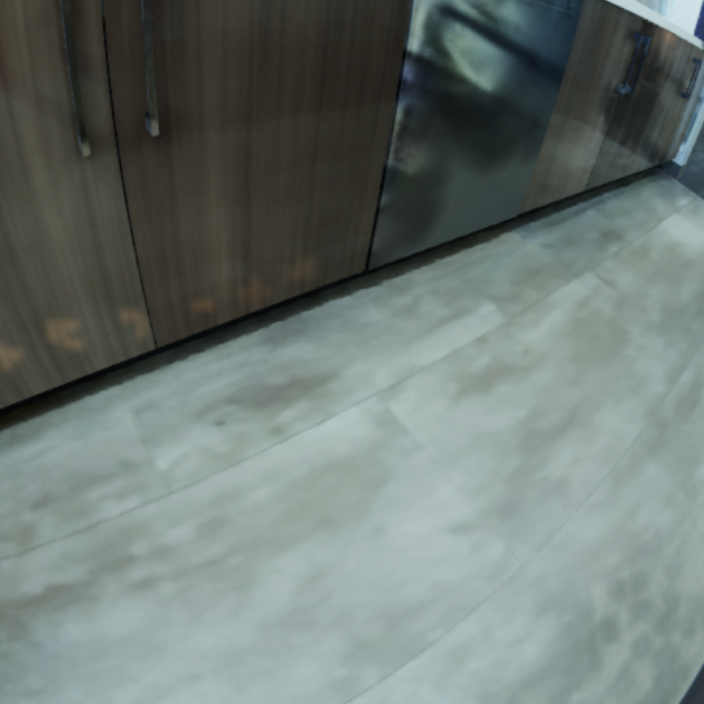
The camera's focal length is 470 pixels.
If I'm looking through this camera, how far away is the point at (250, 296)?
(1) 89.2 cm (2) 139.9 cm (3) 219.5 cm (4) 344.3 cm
(1)
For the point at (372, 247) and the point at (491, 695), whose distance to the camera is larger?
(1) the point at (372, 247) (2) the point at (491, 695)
(1)
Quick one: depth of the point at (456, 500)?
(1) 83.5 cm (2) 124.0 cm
(1)
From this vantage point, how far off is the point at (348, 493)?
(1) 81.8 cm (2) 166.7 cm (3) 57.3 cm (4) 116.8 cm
(1)
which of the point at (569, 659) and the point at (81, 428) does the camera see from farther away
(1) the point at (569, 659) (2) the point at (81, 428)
(2)
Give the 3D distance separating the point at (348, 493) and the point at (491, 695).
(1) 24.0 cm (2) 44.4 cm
(2)
